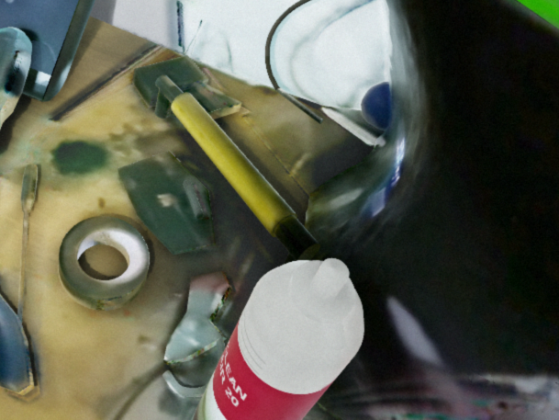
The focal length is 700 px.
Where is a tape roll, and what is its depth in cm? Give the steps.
Pixel: (99, 227)
Endpoints: (103, 215), (103, 310)
Apparent size = 310 − 215 = 95 px
True size ≈ 7.0 cm
Depth = focal length × true size ÷ apparent size = 700 × 7.0 ÷ 95 = 51.6 cm
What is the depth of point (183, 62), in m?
0.629
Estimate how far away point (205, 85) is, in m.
0.624
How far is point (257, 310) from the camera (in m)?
0.306
